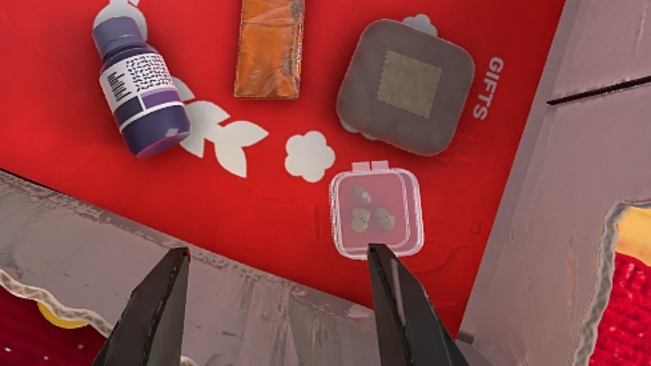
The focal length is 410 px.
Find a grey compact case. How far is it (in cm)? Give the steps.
Location: (412, 72)
Edges: (350, 65), (463, 110)
Apparent size = √((463 − 350)² + (110 − 65)²) = 122 px
Physical size ≈ 5.1 cm
Distance from the camera = focal length × physical size ÷ apparent size = 410 × 5.1 ÷ 122 = 17.1 cm
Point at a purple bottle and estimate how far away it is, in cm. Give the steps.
Location: (144, 132)
Edges: (123, 50), (164, 150)
Apparent size = √((164 − 123)² + (150 − 50)²) = 108 px
Physical size ≈ 4.4 cm
Distance from the camera = focal length × physical size ÷ apparent size = 410 × 4.4 ÷ 108 = 16.7 cm
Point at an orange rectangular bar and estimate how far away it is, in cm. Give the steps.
Location: (268, 64)
Edges: (242, 14), (303, 17)
Apparent size = √((303 − 242)² + (17 − 14)²) = 61 px
Physical size ≈ 2.8 cm
Distance from the camera = focal length × physical size ÷ apparent size = 410 × 2.8 ÷ 61 = 18.8 cm
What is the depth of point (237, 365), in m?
0.132
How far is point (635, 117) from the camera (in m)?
0.143
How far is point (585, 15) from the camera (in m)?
0.194
